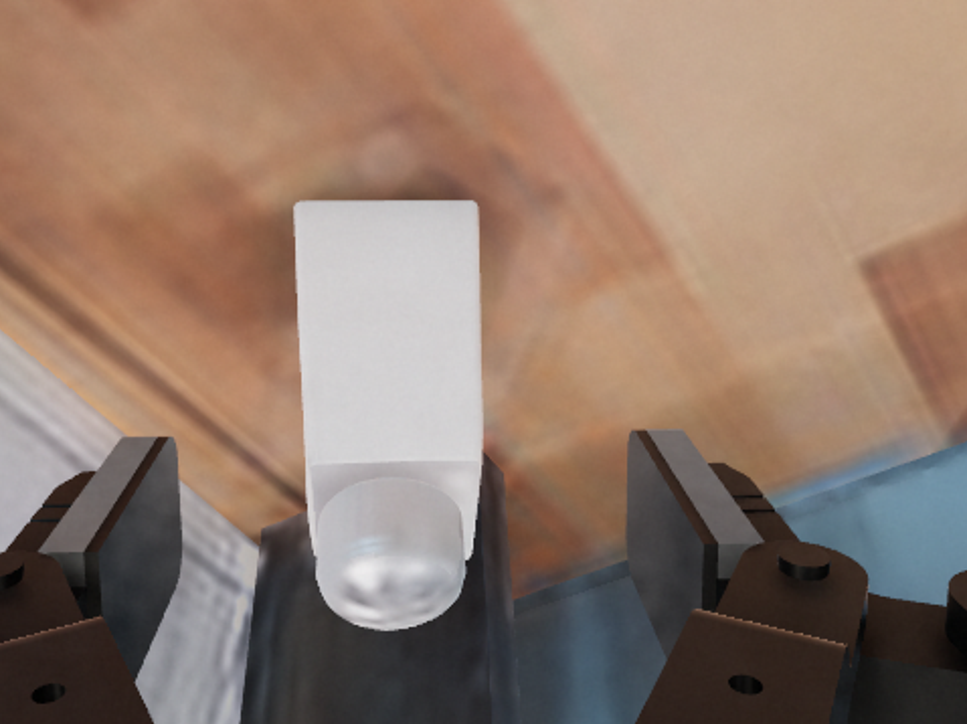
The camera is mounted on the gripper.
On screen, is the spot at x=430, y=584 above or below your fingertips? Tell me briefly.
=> The spot at x=430, y=584 appears below the fingertips in the image.
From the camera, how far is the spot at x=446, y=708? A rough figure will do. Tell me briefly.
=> Depth: 20 centimetres.
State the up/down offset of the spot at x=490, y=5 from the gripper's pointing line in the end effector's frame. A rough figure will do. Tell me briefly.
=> Estimate: 7 centimetres up.
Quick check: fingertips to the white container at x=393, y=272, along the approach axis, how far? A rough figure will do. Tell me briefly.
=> Looks like 4 centimetres.
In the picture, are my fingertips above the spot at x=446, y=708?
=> Yes.
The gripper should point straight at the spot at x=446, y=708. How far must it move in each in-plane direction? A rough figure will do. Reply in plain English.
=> 1 centimetre right and 6 centimetres down in the gripper's own frame.
